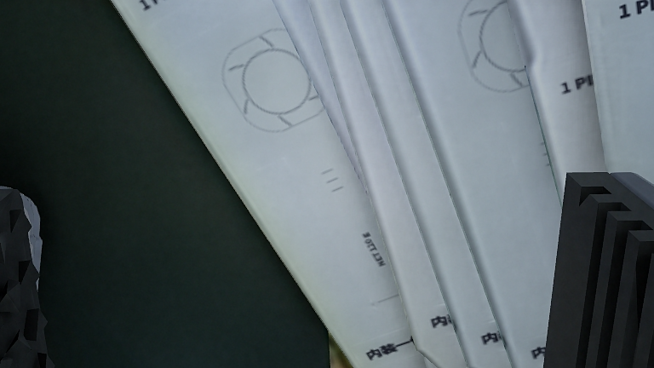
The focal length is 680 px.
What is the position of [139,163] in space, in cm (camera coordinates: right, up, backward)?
(-6.2, 0.7, -22.6)

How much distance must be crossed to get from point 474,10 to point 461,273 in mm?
86

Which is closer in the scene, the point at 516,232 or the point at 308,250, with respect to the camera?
the point at 516,232

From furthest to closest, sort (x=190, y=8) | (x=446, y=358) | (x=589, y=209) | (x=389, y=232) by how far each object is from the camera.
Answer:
(x=446, y=358) > (x=389, y=232) > (x=190, y=8) > (x=589, y=209)

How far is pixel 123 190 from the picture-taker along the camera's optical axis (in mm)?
231

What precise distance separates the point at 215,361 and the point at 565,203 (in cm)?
21.8

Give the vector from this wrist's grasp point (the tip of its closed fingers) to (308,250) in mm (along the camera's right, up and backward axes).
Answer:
(-4, -13, -164)

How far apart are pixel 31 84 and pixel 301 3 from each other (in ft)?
0.297

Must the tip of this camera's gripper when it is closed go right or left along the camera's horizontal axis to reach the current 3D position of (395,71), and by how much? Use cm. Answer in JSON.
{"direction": "right", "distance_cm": 2.2}

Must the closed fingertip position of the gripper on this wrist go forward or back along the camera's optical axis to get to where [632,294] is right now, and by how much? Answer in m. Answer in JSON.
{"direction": "back", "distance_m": 0.017}

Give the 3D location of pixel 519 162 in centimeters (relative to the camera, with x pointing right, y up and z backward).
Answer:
(5.6, 0.6, -20.0)

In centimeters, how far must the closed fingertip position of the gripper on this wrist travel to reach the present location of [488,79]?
13.3

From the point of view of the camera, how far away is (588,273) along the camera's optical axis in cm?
6.1

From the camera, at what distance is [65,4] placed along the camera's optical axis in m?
0.203

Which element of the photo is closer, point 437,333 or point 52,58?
point 52,58

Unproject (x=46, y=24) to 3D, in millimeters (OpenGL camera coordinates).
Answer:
(-85, 48, -206)

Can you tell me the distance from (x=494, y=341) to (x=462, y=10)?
115 mm

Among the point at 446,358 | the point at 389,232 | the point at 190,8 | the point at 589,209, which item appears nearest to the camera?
the point at 589,209

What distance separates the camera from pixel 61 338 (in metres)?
0.258

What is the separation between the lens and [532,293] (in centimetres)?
22.0

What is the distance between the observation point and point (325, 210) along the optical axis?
22.6 centimetres

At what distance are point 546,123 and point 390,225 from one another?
0.189 feet

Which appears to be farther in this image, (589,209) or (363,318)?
(363,318)

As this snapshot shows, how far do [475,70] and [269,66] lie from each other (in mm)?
60

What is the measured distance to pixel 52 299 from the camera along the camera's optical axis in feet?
0.820

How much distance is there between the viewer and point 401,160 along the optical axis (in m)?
0.204

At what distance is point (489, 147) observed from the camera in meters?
0.198
